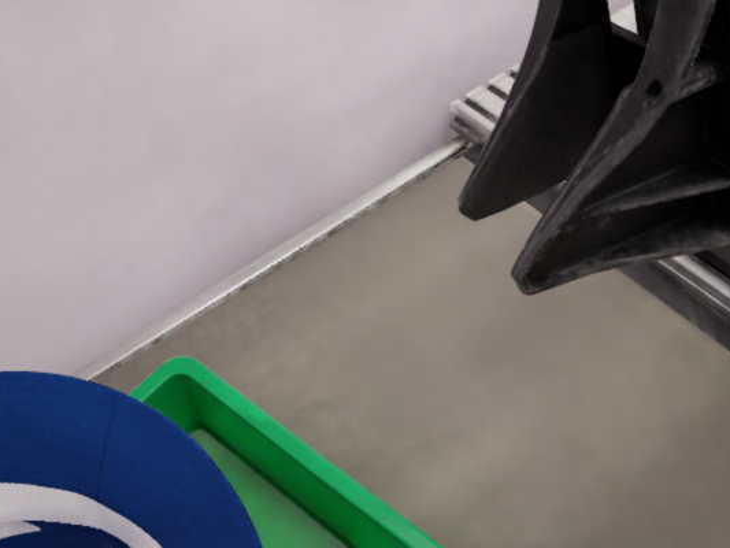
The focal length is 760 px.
How far apart are the surface at (256, 82) and the surface at (512, 89) in real space, point to point? Reply in plain English.
Straight-line distance, the surface at (256, 82) to the surface at (512, 89): 293 millimetres.
Give me the depth of the surface at (71, 51). Use a full sentence.
Along the camera's viewing axis, the surface at (71, 51) is 446 millimetres out.
How far do you reckon the surface at (401, 503) is from the surface at (391, 499)? Use a full sentence.
The actual distance between the surface at (401, 503) and the surface at (391, 499) is close to 7 millimetres.
